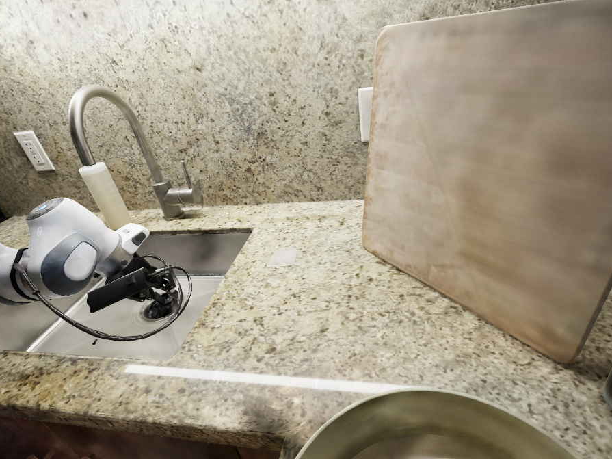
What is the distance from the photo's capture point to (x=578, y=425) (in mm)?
336

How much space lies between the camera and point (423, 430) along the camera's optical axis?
13.76 inches

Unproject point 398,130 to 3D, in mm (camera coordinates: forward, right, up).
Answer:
(524, 147, 155)

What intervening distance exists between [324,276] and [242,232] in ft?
1.03

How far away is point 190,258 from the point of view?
36.17 inches

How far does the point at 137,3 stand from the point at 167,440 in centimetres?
84.7

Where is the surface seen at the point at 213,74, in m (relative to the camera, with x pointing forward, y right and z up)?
(0.770, -0.209, 0.353)

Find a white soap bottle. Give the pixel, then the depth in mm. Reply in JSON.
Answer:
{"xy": [103, 186], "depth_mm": 865}

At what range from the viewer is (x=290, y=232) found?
2.540ft

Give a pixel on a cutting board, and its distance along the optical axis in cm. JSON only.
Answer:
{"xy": [471, 137], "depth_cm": 42.7}

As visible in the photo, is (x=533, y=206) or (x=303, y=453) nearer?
(x=303, y=453)

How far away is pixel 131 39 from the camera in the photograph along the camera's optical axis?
766 mm

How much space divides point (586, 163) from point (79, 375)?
27.93 inches

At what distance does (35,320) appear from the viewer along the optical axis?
0.82m

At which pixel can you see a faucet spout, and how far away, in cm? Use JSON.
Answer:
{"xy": [82, 100], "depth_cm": 65.7}

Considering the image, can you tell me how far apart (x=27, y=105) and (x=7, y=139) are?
152 millimetres

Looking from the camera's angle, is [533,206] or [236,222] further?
[236,222]

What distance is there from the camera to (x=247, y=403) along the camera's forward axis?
41.8cm

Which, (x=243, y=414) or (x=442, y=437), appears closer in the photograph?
(x=442, y=437)

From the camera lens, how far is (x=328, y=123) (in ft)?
2.55
